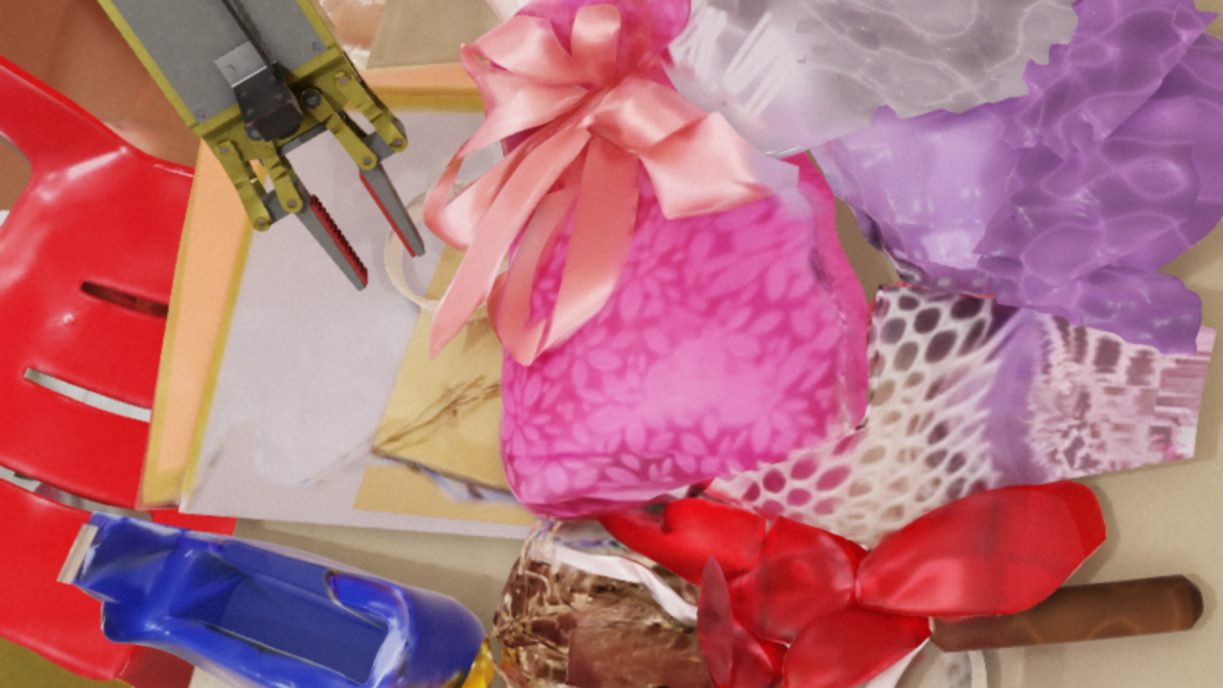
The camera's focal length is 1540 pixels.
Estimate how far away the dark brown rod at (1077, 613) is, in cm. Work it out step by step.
Physical span ≈ 12.9 cm
Edges: (930, 629), (1202, 600)
Span in the image = √((1202 - 930)² + (629 - 600)²) = 274 px
Depth = focal length · physical span / span in the image = 1540 · 12.9 / 274 = 72.5 cm
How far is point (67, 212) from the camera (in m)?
1.243
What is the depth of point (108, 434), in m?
1.168
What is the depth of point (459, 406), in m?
0.873
